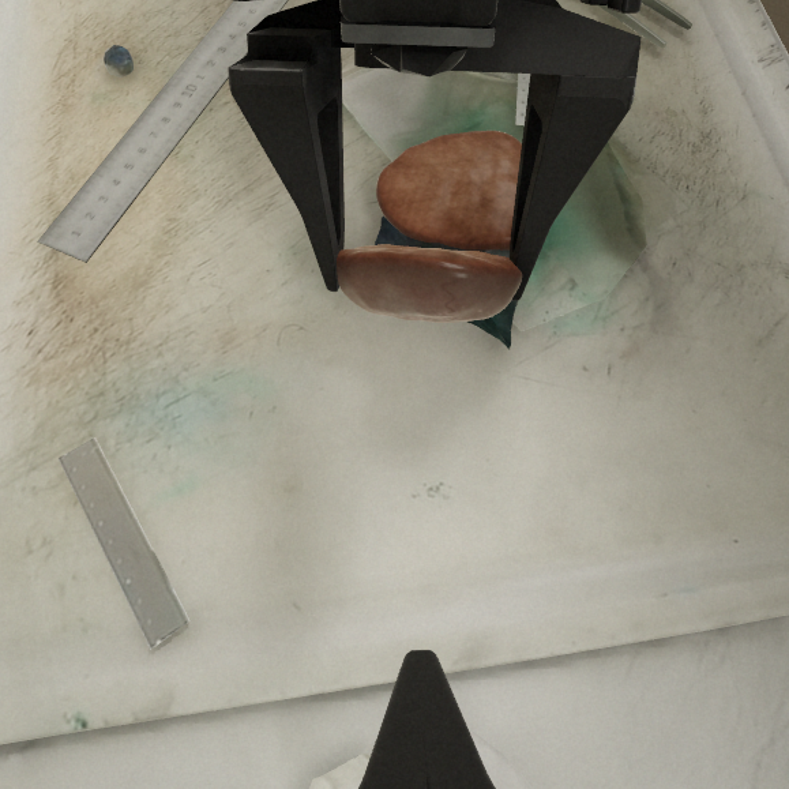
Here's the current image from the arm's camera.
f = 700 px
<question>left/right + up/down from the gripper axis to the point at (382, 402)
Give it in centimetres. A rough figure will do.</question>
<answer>1 centimetre left, 3 centimetres down</answer>
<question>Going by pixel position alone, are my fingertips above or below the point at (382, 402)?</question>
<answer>Below</answer>
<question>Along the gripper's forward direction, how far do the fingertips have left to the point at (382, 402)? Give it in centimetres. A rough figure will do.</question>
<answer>Roughly 15 centimetres</answer>
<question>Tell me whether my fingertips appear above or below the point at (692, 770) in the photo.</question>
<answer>Above</answer>
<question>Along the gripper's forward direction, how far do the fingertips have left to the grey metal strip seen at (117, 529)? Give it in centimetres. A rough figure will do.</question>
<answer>Roughly 11 centimetres</answer>
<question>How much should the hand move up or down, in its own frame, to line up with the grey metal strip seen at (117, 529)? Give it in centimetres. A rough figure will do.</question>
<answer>6 centimetres down</answer>
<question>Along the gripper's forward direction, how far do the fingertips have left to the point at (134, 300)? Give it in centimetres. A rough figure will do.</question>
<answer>Roughly 18 centimetres</answer>
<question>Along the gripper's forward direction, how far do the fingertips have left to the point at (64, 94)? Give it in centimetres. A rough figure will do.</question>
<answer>Roughly 27 centimetres</answer>
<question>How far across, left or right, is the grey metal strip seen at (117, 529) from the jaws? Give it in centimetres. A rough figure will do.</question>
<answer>10 centimetres left</answer>
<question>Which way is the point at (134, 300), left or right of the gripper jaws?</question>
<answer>Left</answer>
